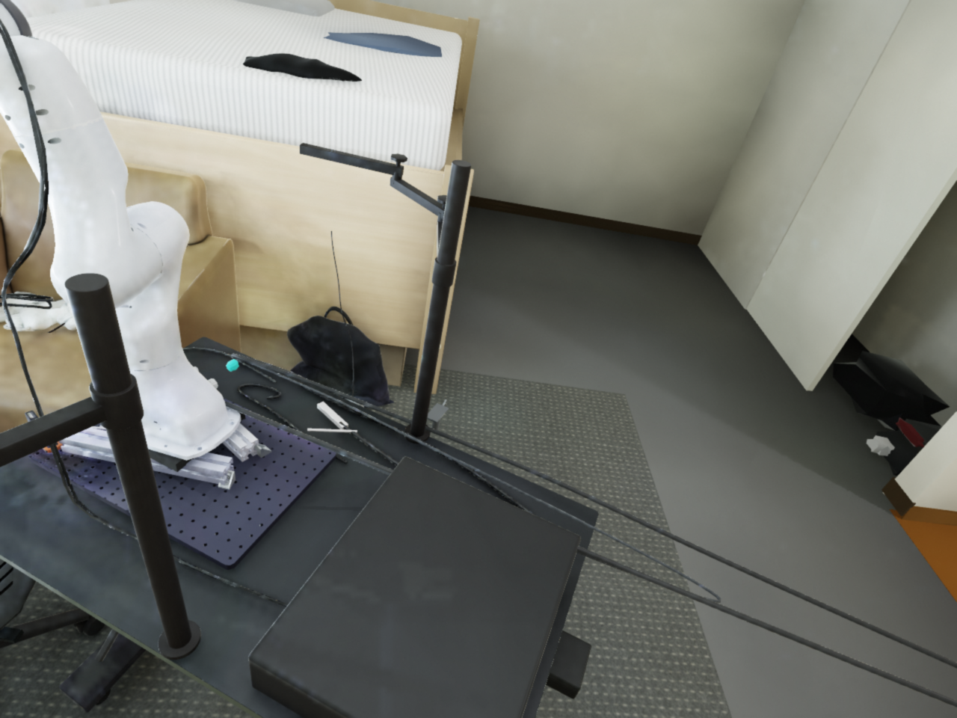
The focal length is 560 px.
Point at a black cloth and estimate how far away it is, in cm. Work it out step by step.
Pixel: (306, 68)
Endpoints: (247, 56), (360, 78)
Size in pixels = √((360 − 247)² + (78 − 56)²) = 115 px
Real size ≈ 37.8 cm
Depth = focal length × real size / size in pixels = 560 × 37.8 / 115 = 184.1 cm
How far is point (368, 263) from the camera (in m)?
2.123
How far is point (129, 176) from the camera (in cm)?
177.2
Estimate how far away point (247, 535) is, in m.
0.971
